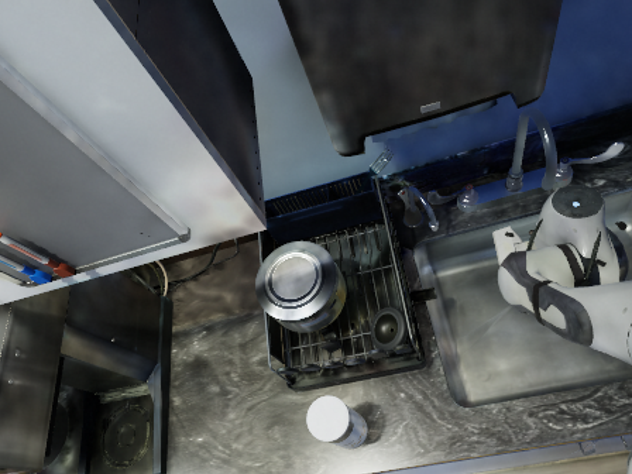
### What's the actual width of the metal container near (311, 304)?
approximately 18.1 centimetres

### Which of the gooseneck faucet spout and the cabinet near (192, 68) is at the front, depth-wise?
the cabinet

